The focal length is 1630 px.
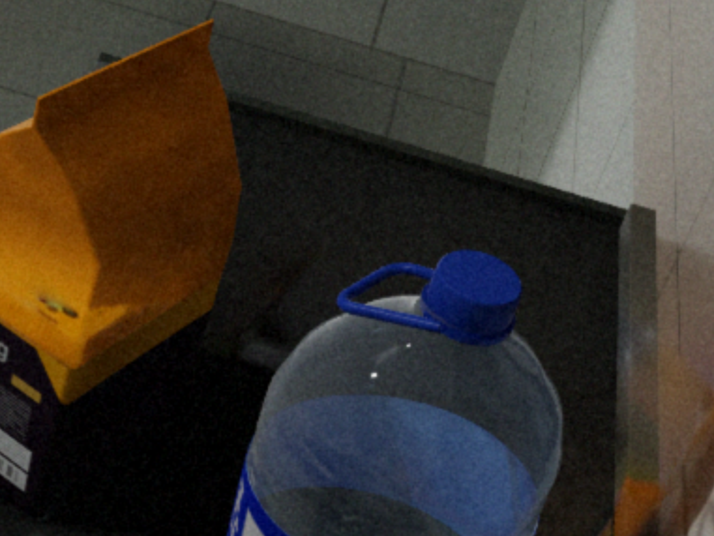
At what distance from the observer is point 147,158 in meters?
0.964

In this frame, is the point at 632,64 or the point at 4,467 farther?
the point at 632,64

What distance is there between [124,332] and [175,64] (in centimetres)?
16.8

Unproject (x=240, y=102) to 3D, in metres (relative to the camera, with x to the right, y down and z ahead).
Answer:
(-0.107, -0.152, 1.495)

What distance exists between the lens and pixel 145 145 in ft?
3.159

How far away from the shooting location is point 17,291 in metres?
0.978

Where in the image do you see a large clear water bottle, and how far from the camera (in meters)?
[424,416], 0.840 meters

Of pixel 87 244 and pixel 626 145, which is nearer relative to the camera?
pixel 87 244

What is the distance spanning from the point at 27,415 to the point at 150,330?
9.4cm

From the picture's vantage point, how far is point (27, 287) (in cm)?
97.2

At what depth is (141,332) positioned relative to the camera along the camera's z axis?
1.030 metres

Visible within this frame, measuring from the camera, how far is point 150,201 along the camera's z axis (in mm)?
968

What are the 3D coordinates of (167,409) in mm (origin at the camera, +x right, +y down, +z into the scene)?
(-133, 100, 1146)

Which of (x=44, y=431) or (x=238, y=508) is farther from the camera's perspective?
(x=44, y=431)

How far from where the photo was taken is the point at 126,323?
1002 mm

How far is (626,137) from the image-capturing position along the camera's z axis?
1.755m

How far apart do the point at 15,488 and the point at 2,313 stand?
13.0cm

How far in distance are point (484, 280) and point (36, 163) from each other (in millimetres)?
267
